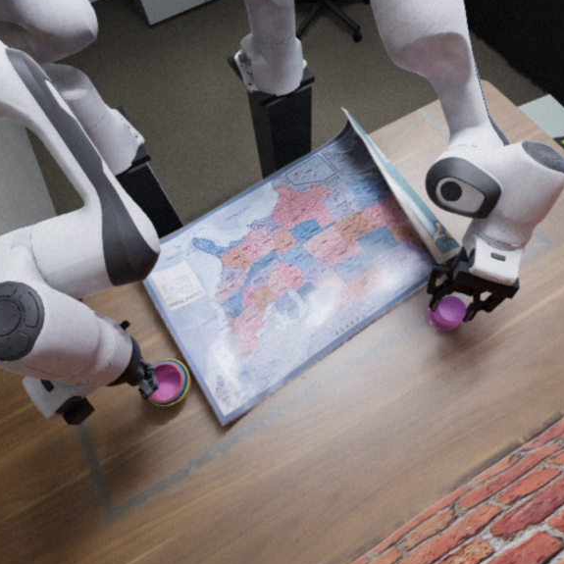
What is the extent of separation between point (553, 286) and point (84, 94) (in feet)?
3.477

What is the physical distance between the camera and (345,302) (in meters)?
0.830

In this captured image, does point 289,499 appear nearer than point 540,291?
Yes

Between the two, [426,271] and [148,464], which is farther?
[426,271]

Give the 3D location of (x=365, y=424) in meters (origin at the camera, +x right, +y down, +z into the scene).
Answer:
(0.157, 0.267, 0.743)

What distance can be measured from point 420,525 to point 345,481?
140 millimetres

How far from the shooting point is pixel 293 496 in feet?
2.320

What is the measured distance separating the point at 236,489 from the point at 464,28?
809 millimetres

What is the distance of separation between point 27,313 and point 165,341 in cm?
48.8

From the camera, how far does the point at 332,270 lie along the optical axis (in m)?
0.862

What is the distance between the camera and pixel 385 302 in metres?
0.818

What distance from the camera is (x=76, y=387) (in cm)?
46.3

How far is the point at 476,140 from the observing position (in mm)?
602

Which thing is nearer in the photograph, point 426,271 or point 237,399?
point 237,399

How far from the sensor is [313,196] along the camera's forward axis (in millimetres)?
934

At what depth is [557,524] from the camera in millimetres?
414

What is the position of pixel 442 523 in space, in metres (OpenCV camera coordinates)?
(0.235, 0.352, 0.579)
